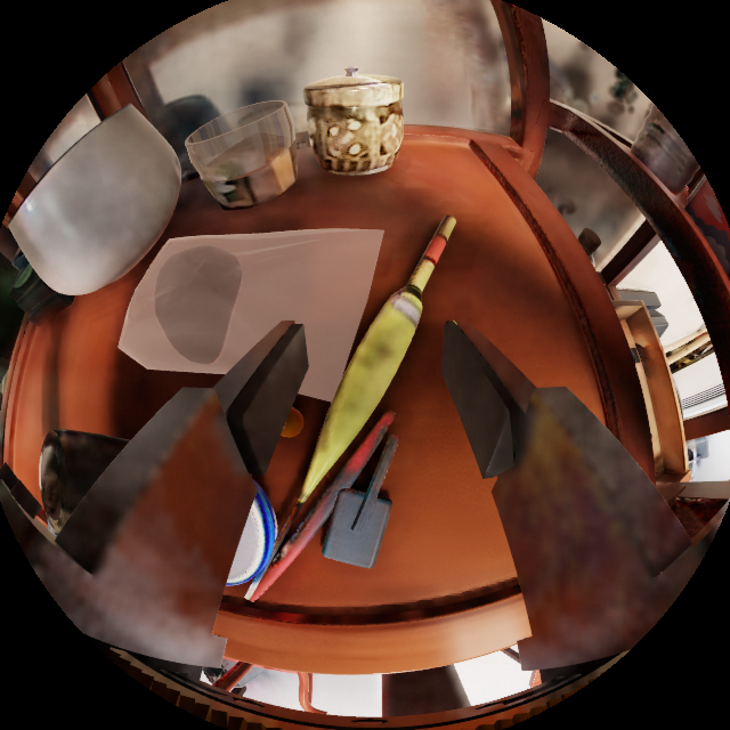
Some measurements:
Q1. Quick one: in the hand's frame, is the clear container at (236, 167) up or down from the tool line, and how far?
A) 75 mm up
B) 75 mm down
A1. A

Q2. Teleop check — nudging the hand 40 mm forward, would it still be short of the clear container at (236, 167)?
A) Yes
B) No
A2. A

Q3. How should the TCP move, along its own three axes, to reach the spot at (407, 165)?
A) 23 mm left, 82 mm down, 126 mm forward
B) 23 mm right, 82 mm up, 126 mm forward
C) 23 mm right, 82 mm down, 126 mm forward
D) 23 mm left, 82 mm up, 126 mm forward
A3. B

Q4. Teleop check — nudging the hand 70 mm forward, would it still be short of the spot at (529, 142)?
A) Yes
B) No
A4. A

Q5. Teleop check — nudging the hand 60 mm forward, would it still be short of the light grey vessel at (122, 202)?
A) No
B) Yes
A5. A

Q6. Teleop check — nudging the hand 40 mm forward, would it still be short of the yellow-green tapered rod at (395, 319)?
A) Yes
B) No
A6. B

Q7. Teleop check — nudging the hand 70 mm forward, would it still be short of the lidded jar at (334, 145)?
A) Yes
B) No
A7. A

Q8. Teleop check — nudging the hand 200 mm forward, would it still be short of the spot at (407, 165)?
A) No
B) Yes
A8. A

